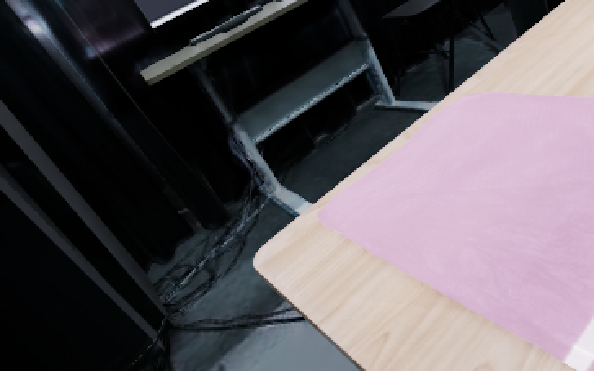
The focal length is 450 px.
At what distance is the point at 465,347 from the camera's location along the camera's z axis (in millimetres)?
225

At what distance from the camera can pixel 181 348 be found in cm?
151.4

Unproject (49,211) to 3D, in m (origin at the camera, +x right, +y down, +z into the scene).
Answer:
(-0.633, 0.064, 1.409)

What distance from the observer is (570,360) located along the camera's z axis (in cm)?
18.5

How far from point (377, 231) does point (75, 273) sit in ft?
3.872

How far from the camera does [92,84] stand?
1.876 m

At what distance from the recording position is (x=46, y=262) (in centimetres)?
130.8

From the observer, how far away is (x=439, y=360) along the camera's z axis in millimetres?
228

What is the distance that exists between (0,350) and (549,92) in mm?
1399

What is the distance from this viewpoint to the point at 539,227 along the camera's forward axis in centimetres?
25.5

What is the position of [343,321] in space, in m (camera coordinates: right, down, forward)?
(0.035, 0.086, 0.291)

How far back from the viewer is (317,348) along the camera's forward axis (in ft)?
3.882

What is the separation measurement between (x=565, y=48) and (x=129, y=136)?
1.790 m

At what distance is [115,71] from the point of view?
6.264ft

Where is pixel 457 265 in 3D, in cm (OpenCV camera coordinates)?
(10.4, 5.0, 26.9)

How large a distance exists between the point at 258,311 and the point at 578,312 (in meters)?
1.313
